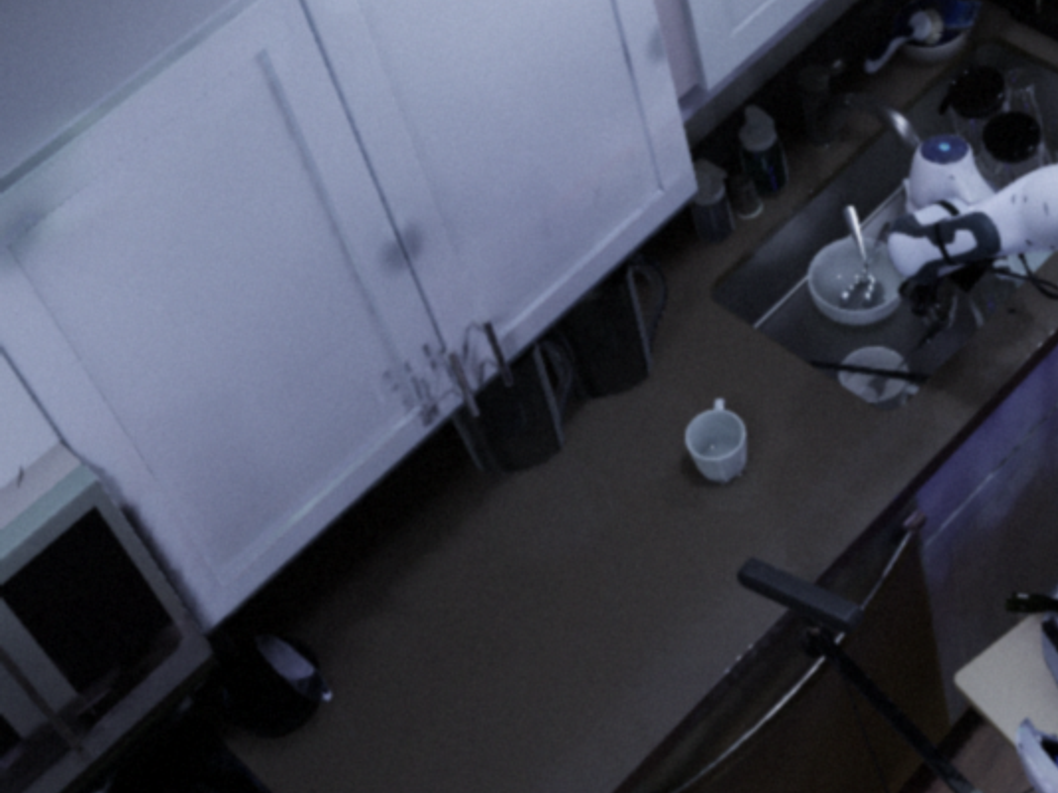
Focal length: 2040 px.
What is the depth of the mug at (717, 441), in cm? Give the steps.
True size ≈ 10.6 cm
Edges: (702, 412), (735, 477)
Size in pixels = √((735 − 702)² + (477 − 412)²) = 73 px
Depth = focal length × true size / size in pixels = 2040 × 10.6 / 73 = 296.2 cm
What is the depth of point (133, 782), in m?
2.86
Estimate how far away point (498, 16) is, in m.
2.36
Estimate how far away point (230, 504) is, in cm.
240.8
